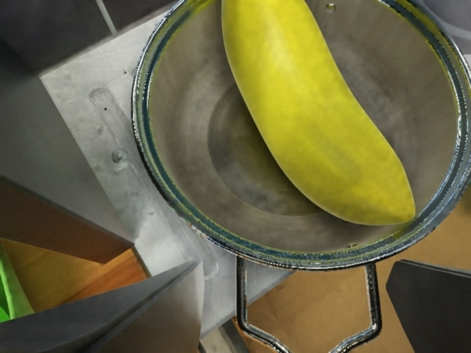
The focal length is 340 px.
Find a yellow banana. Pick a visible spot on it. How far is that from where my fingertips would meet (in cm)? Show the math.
Where the fingertips would meet: at (296, 272), depth: about 9.5 cm
Yellow banana: at (292, 93), depth: about 9.8 cm
Ahead = object depth - fingertip depth = 9.8 - 9.5 = 0.3 cm
Right of the fingertips: about -0.1 cm
Down from the fingertips: about -5.1 cm
Straight-line distance = sqrt(ahead^2 + right^2 + down^2) = sqrt(0.3^2 + (-0.1)^2 + (-5.1)^2) = 5.1 cm
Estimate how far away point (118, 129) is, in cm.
12.8
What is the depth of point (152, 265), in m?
0.112
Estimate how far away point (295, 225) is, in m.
0.115
